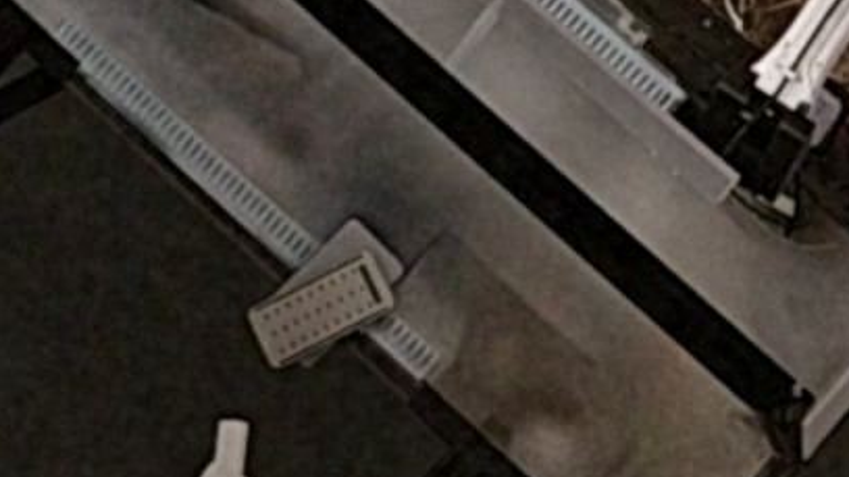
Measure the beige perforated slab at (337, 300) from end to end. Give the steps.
Actual span ≈ 14.6 cm
Opposite edges: (260, 341), (384, 277)
Span in pixels = √((384 - 260)² + (341 - 277)²) = 140 px
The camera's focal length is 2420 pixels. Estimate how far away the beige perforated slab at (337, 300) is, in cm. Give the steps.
Depth = focal length · actual span / span in pixels = 2420 · 14.6 / 140 = 252.4 cm
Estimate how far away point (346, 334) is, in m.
2.534
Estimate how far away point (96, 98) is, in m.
2.626
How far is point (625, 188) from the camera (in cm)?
255.6
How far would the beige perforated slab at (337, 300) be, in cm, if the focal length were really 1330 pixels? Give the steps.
Depth = focal length · actual span / span in pixels = 1330 · 14.6 / 140 = 138.7 cm
